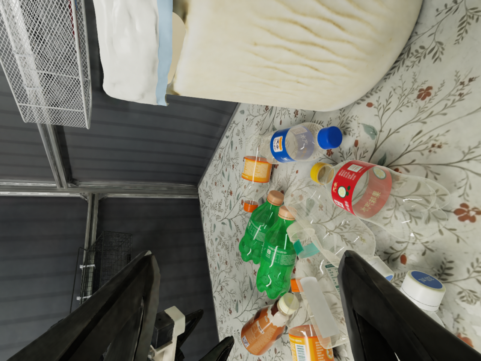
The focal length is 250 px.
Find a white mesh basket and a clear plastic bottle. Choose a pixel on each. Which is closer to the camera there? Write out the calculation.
White mesh basket: pixel (73, 5), depth ≈ 33.5 cm
Clear plastic bottle: pixel (392, 195), depth ≈ 22.8 cm
Depths: 22.8 < 33.5
Closer to the camera: clear plastic bottle
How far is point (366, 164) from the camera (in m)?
0.276
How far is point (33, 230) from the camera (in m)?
0.774
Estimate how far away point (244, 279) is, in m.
0.617
